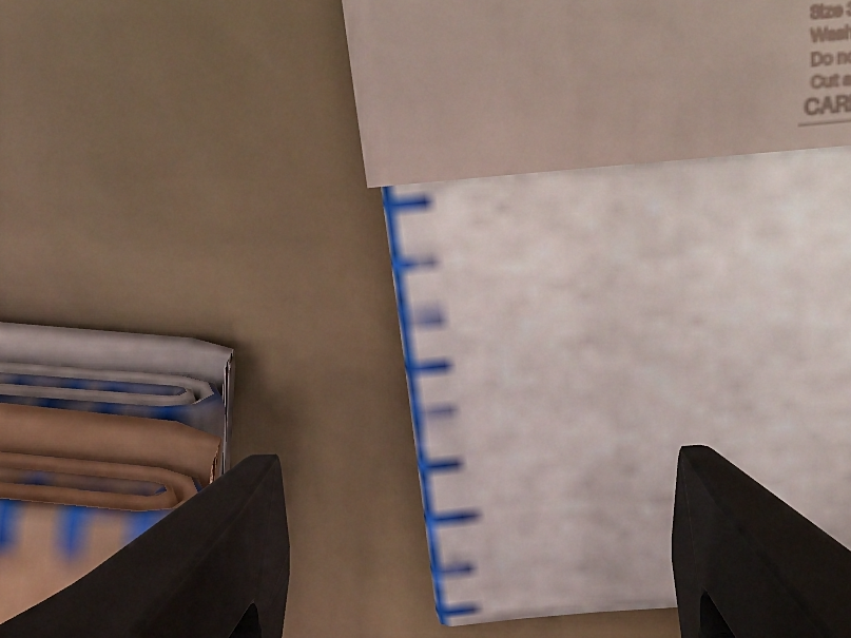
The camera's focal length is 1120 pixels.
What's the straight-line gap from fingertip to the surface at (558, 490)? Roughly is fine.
Roughly 8 cm
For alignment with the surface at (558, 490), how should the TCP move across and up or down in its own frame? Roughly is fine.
Right 1 cm, down 5 cm
